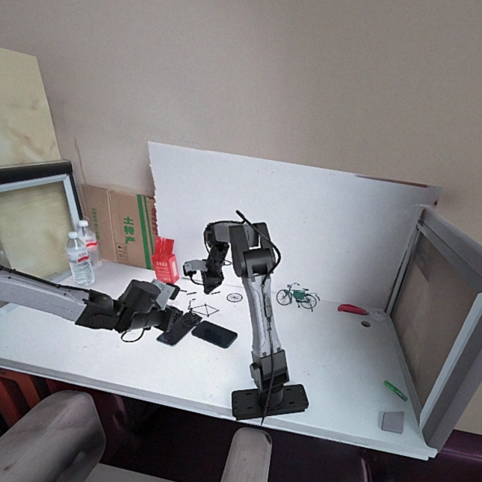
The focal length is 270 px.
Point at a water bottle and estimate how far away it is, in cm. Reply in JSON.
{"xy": [73, 250], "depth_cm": 106.7}
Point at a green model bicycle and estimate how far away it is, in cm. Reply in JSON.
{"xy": [299, 295], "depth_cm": 110.9}
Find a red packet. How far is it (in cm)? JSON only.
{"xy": [161, 263], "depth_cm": 117.8}
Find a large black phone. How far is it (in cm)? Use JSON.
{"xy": [203, 329], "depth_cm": 96.0}
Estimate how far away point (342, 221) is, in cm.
102.6
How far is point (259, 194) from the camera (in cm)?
103.2
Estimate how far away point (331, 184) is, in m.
0.974
